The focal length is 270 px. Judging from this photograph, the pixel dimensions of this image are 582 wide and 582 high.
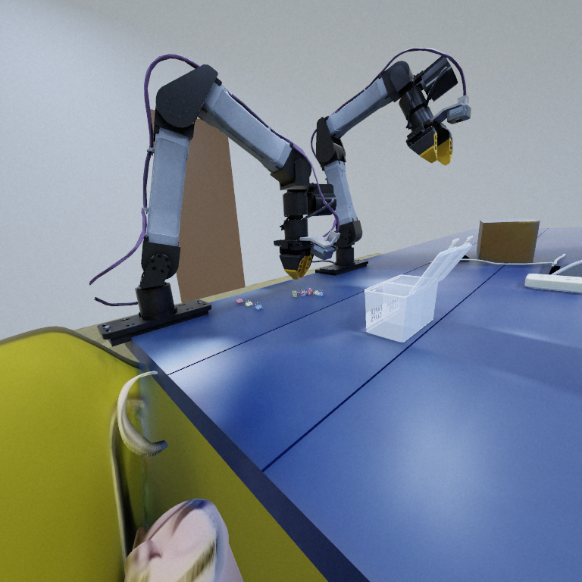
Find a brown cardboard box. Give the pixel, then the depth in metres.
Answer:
(508, 248), 0.862 metres

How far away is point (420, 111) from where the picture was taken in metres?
0.679

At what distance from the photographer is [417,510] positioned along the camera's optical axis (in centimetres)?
17.2

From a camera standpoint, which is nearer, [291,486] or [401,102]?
[291,486]

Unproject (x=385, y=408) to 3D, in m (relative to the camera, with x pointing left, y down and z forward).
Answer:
(-0.093, 0.116, 0.263)

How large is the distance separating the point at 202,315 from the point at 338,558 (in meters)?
0.474

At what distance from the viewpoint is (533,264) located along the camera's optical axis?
0.807 metres

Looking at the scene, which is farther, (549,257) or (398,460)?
(549,257)

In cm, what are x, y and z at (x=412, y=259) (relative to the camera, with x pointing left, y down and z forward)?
(-47.7, -12.3, 104.5)

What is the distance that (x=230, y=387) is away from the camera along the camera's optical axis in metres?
0.313

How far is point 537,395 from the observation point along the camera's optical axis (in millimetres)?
267

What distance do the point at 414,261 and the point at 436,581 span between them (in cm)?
97.7

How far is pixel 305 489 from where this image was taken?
190 mm

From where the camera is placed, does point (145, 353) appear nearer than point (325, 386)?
No

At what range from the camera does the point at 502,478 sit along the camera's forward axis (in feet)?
0.618

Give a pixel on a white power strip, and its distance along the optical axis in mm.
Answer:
[569,282], 549 mm

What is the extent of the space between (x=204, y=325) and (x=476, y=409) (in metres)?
0.432

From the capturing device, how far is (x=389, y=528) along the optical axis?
16.3cm

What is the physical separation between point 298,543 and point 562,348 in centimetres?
39.8
